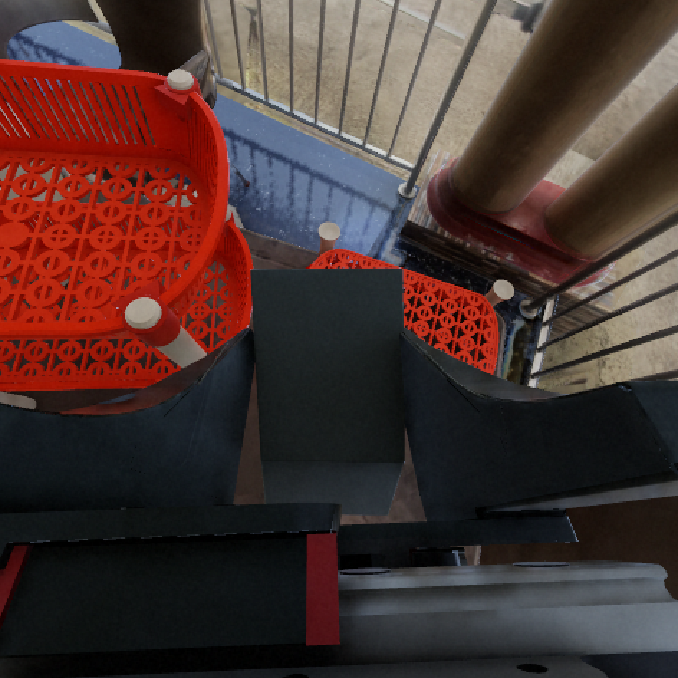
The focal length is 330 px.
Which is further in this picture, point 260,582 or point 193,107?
point 193,107

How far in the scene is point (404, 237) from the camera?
4.488 ft

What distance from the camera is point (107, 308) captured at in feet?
1.240

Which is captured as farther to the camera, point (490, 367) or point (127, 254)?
point (490, 367)

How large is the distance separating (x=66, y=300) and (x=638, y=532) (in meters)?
0.764

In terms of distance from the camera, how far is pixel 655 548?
1.551 ft

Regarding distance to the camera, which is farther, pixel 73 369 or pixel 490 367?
pixel 490 367

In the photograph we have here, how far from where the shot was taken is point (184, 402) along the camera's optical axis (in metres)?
0.082

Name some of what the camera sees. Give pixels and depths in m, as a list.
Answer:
- dark gray box (358,428): 0.132 m
- red basket (484,305): 0.480 m

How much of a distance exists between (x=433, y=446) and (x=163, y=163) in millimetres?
321

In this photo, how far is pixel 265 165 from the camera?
1.403m

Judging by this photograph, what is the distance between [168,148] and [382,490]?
31.4 cm

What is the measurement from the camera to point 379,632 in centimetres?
3.1

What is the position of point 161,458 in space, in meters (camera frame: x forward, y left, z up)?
(0.072, 0.039, -0.027)

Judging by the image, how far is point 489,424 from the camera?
2.65 inches

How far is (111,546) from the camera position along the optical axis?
3.0 cm

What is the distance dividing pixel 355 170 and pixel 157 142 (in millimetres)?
1355

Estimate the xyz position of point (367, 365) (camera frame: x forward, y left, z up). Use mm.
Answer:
(133, -11, -11)
